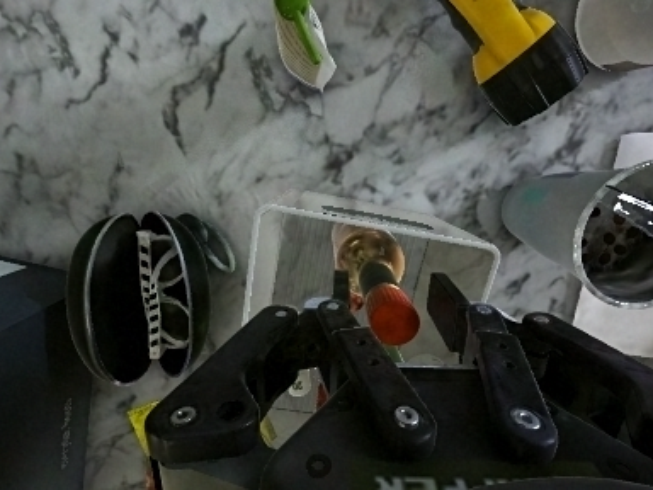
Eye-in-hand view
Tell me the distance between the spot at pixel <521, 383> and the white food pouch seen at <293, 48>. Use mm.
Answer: 230 mm
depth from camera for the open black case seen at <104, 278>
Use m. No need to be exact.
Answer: 0.31 m
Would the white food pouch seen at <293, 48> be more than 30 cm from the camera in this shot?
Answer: no
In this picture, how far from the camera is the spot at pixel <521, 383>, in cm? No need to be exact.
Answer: 8 cm
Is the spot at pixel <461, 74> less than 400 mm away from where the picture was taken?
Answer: yes
